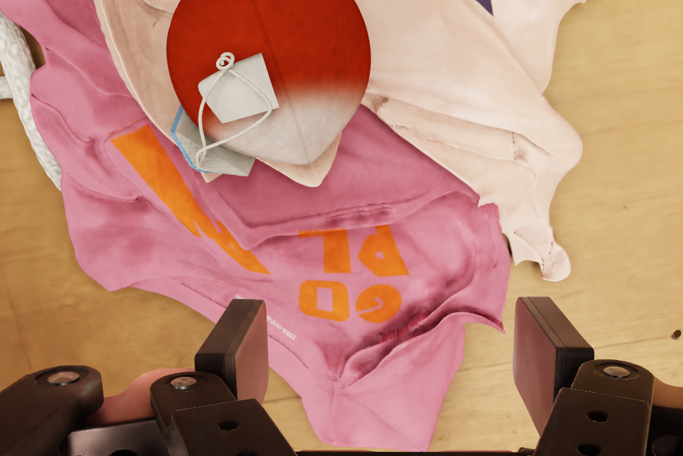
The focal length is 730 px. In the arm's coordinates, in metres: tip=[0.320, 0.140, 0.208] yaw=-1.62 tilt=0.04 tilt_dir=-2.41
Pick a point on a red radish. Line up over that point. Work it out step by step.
Red radish: pixel (263, 64)
Where the gripper would land: (365, 197)
Error right in the image ~ -0.036 m
Error up in the image ~ 0.060 m
Image right, in the arm's axes = (cos(yaw), sin(yaw)) = (cos(-1.62), sin(-1.62)) = (-0.049, -0.999)
Image up, in the arm's axes = (-sin(yaw), cos(yaw)) = (0.999, -0.049)
Move = error right * image right + error up * image up = -0.036 * (-0.049, -0.999) + 0.060 * (0.999, -0.049) = (0.062, 0.033) m
Goal = tip + move = (0.320, 0.140) + (0.062, 0.033) = (0.382, 0.173) m
Distance to move = sqrt(0.062**2 + 0.033**2) = 0.070 m
Lined up before the move (within 0.02 m)? 0.070 >= 0.02, so no
